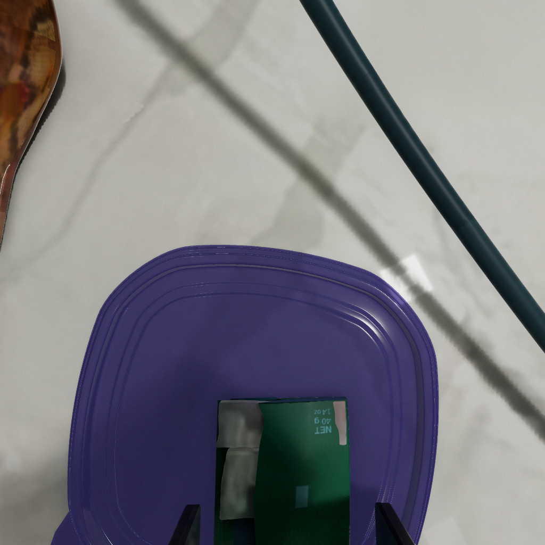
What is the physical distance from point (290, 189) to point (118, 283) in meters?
0.098

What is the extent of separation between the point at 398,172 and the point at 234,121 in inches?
3.44

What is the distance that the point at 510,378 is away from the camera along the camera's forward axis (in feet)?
0.656

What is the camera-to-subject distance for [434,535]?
19.5cm

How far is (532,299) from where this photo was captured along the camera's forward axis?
15.1cm

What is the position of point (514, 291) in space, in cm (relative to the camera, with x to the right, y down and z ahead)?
(8.8, 0.7, 15.0)

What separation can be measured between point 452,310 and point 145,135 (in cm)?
17.7

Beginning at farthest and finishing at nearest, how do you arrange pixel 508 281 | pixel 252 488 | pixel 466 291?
pixel 466 291 → pixel 252 488 → pixel 508 281

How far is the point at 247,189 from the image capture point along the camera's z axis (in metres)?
0.207

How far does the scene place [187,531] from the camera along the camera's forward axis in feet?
0.485

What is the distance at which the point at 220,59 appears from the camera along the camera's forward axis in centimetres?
21.3

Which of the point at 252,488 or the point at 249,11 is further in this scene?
the point at 249,11

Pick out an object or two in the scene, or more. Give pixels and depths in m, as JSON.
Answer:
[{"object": "dark cable", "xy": [363, 78], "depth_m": 0.138}]

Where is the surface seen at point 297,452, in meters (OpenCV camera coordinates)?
(0.011, 0.079, 0.180)

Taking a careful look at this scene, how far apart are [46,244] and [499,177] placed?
23.0 centimetres

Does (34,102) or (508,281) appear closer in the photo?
(508,281)

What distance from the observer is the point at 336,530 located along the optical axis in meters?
0.178

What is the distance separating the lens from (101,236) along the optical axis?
206 millimetres
